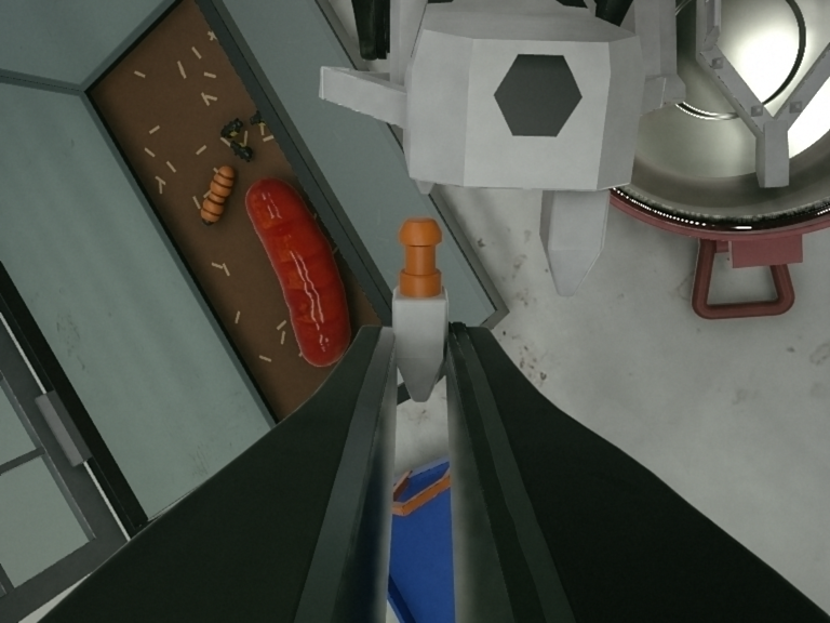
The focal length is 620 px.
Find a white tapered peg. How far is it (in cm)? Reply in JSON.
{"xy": [424, 300], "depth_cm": 9.9}
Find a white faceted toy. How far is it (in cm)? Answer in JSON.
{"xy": [553, 103], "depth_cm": 8.0}
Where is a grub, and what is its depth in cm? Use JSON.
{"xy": [222, 183], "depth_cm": 31.6}
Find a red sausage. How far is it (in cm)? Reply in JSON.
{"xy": [323, 323], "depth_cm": 29.4}
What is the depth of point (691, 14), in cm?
25.2
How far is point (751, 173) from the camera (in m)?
0.26
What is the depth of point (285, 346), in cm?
33.2
